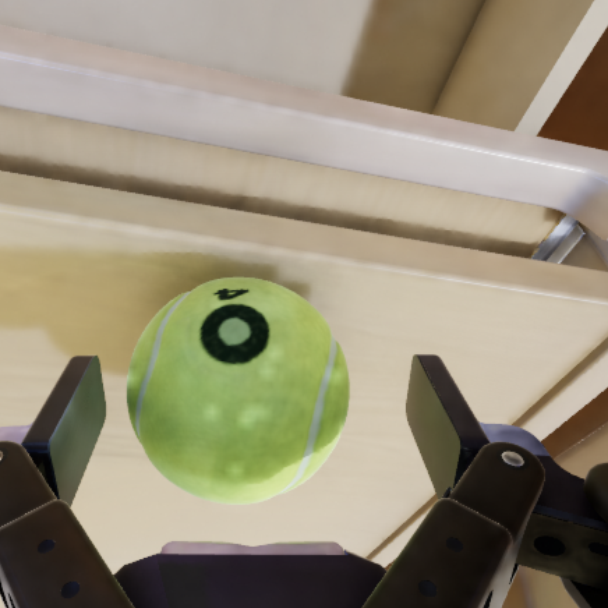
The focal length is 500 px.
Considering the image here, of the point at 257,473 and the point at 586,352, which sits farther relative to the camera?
the point at 586,352

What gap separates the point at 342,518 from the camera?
1.074 ft

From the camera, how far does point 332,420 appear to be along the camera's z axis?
0.446 ft

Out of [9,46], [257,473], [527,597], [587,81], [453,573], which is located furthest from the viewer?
[527,597]

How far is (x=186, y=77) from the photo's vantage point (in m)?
0.164

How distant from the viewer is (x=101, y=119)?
16.3cm

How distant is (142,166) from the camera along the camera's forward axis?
182 millimetres

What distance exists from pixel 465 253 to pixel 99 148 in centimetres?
13.7

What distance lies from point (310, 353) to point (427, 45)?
0.767 ft

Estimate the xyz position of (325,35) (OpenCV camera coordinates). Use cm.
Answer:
(1.1, -15.0, 28.0)

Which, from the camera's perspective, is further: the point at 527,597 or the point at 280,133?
the point at 527,597

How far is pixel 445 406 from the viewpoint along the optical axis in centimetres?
11.9

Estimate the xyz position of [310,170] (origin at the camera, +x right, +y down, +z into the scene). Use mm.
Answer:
(2, -50, 190)

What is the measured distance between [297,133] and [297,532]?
10.65 inches

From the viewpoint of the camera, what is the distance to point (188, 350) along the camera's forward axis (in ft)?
0.410

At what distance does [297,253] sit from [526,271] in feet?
0.281

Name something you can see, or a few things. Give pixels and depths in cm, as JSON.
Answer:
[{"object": "yellow green ball", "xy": [267, 414], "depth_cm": 12.3}]

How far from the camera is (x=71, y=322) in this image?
0.585 feet
